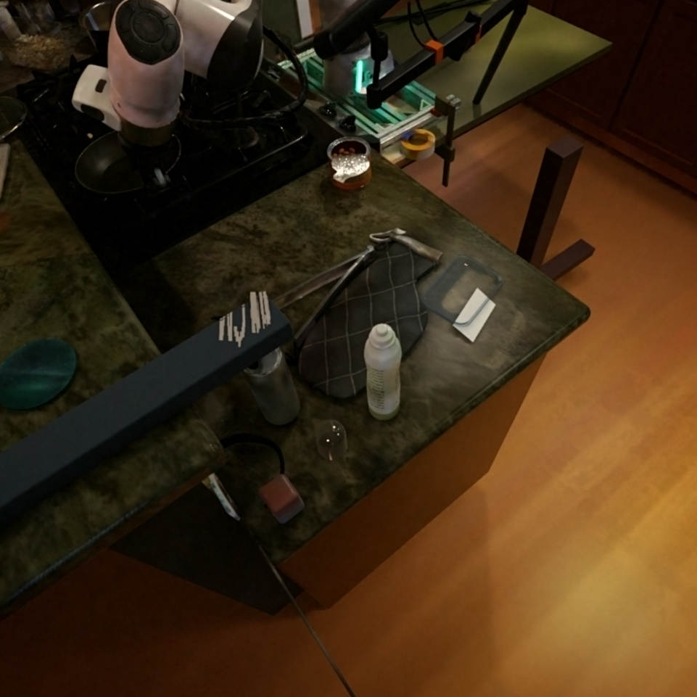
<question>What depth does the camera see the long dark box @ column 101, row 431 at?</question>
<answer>Depth: 54 cm.</answer>
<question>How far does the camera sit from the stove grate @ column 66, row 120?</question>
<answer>It's 117 cm away.</answer>
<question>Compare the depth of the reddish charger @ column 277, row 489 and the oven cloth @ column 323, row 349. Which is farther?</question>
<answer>The oven cloth lies farther out.</answer>
